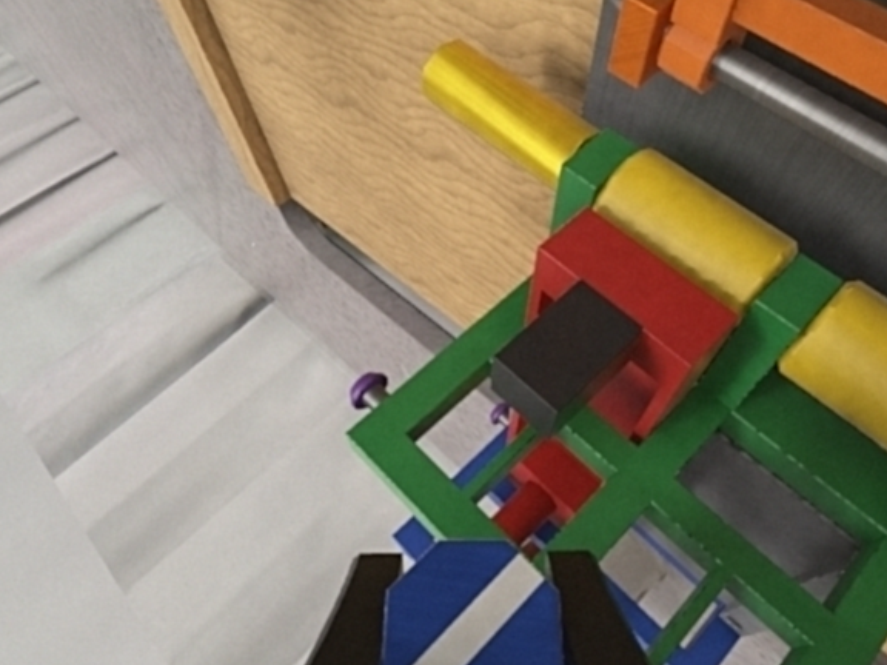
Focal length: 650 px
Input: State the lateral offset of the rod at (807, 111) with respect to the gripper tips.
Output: Right: 2.2 inches
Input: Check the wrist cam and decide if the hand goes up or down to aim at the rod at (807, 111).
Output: Up
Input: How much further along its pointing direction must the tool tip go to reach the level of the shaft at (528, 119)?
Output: 3.5 inches
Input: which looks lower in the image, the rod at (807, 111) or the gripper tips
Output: The gripper tips
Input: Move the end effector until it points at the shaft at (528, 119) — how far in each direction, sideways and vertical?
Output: Right: 0.5 inches; up: 1.9 inches
